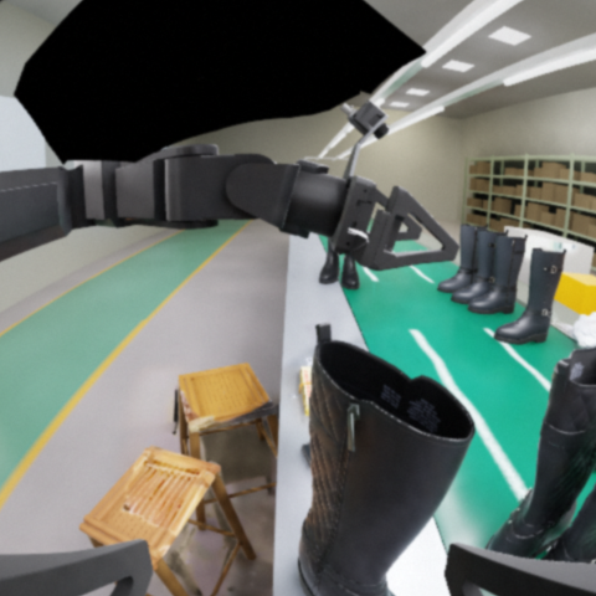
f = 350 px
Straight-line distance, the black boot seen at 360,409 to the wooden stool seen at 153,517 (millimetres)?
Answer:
793
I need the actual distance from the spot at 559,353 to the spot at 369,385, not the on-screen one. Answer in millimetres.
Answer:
1088
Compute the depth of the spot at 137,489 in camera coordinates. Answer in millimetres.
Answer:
790
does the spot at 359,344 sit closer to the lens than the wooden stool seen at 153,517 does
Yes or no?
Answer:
no
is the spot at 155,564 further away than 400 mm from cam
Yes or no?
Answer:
yes
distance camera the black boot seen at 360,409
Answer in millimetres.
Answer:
212
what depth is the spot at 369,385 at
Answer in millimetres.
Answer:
280
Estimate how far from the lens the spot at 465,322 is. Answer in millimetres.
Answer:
1234
